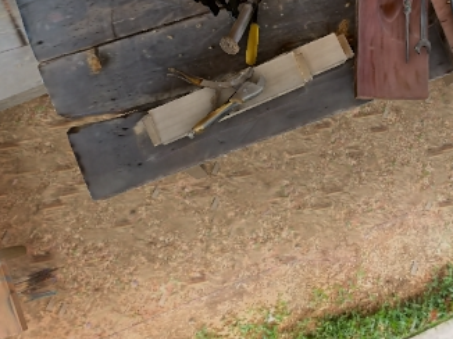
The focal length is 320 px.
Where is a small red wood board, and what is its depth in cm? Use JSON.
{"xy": [374, 21], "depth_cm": 82.8}
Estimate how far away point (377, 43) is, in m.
0.824
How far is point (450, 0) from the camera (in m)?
0.859
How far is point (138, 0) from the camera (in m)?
0.799
